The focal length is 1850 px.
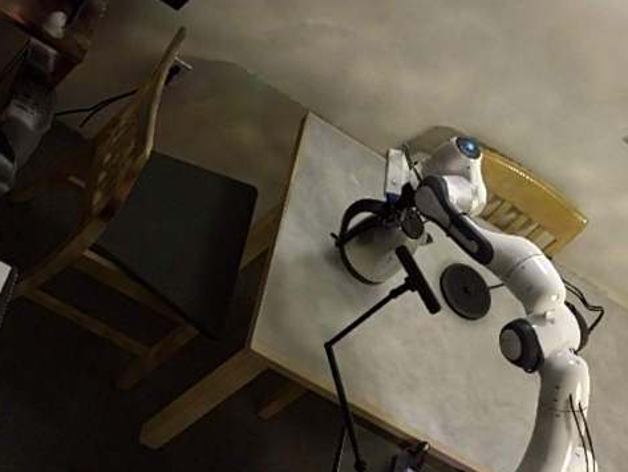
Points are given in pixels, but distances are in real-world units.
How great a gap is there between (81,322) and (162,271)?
300mm

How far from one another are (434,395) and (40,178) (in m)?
1.249

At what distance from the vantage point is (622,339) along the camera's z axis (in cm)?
509.6

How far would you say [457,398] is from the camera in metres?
4.629

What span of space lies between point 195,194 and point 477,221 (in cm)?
76.4

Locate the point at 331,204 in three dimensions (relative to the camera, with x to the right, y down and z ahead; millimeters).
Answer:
(44, -81, 4687)

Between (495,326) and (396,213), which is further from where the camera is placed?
(495,326)

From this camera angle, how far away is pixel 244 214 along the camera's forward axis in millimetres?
4906

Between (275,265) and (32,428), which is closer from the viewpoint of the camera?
(275,265)

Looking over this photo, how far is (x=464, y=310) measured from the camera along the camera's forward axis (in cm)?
476.0

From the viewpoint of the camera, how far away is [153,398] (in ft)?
16.570

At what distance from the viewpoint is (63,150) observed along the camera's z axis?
526.6 centimetres

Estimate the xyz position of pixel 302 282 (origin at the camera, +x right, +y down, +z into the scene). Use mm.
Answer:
(-29, 113, 4507)

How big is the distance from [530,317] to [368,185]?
86.8cm

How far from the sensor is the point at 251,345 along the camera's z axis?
4326mm

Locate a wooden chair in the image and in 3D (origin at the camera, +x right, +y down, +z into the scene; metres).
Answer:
[502,169], at (0.506, -0.178, 4.944)

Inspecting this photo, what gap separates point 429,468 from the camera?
4.500m

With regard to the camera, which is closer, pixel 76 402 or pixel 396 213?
pixel 396 213
